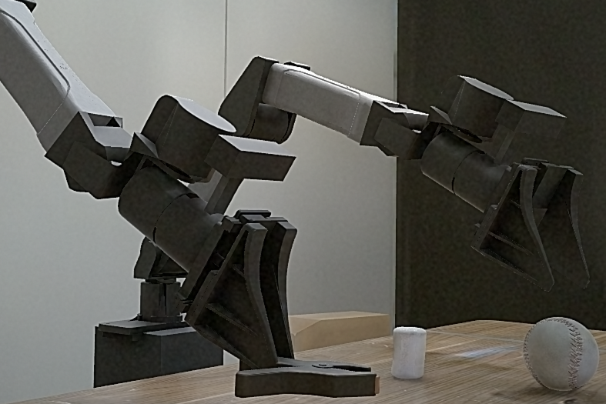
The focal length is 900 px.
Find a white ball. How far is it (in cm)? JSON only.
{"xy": [555, 353], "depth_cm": 89.1}
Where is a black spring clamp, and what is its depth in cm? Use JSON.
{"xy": [333, 374], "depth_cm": 67.1}
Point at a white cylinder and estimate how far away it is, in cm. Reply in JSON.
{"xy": [406, 339], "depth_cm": 96.0}
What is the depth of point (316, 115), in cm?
114.9
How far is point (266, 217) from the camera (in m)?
0.75
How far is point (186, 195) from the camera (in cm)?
77.8
